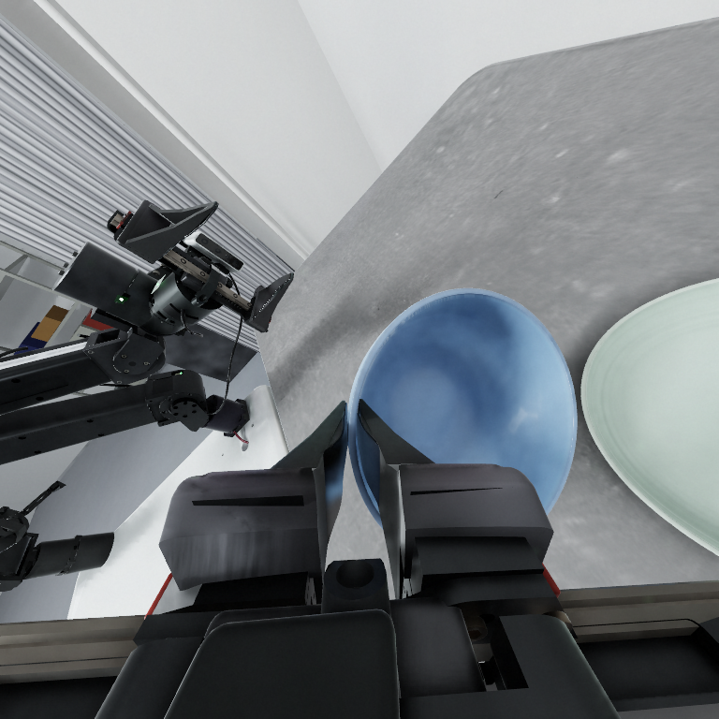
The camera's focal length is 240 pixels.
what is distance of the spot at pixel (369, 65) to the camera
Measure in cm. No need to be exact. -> 74
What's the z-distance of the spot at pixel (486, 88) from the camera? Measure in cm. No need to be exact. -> 46
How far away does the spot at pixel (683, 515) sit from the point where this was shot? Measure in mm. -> 157
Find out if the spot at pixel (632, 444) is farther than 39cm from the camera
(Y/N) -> N
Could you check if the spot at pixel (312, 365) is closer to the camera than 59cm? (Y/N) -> Y
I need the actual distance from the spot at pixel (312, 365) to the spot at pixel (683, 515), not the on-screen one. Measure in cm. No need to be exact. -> 42
